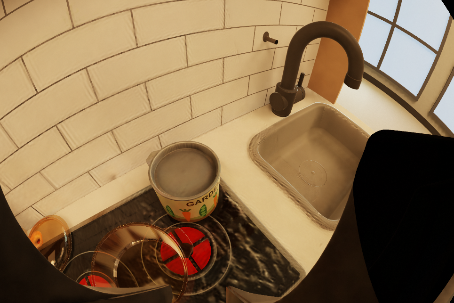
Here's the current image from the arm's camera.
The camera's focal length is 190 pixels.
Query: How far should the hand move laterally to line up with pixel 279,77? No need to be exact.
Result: Probably 13 centimeters to the right.
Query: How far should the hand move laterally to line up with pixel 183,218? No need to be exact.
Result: Probably 2 centimeters to the left.
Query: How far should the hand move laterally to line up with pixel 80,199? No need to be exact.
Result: Probably 17 centimeters to the left.
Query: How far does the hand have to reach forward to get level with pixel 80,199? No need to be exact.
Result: 12 centimeters or so.
